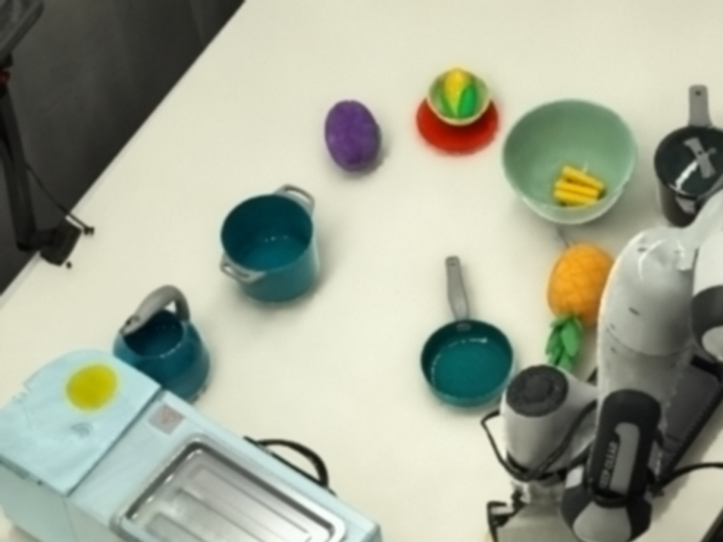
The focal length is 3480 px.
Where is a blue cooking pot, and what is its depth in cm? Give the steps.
Pixel: (271, 237)
Edges: (264, 195), (271, 303)
Size in the image = sqrt((271 - 264)^2 + (303 - 195)^2) = 108 px
Actual size ≈ 13.3 cm
Distance = focal length * actual size / size in the image = 3480 * 13.3 / 108 = 428.6 cm
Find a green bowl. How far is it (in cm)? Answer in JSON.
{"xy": [532, 153], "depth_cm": 432.9}
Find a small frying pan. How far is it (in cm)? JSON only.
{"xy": [460, 357], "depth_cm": 422.7}
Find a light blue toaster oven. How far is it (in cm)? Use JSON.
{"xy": [72, 459], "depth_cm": 393.7}
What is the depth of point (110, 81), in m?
4.66
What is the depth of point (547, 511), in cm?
386.5
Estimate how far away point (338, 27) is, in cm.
448.8
